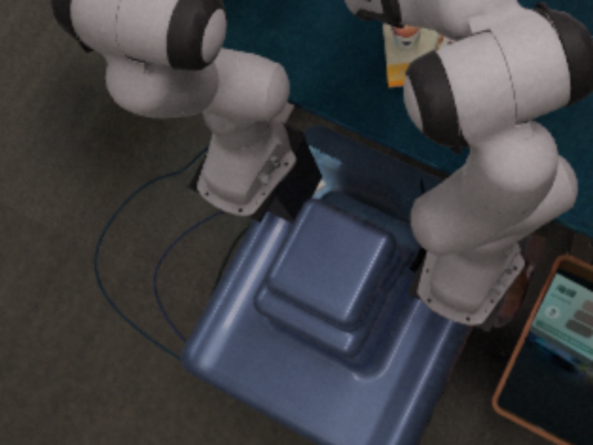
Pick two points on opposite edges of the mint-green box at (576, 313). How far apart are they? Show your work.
Actual size ≈ 15.9 cm
Edges: (559, 348), (590, 289)
Size in pixels = √((590 − 559)² + (348 − 289)²) = 67 px
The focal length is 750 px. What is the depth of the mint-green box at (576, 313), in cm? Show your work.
Distance from the camera = focal length × actual size / size in pixels = 750 × 15.9 / 67 = 178.0 cm
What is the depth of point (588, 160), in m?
1.492
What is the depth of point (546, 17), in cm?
82.6
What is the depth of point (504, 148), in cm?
85.3
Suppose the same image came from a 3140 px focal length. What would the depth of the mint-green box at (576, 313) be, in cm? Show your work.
Distance from the camera = focal length × actual size / size in pixels = 3140 × 15.9 / 67 = 745.2 cm
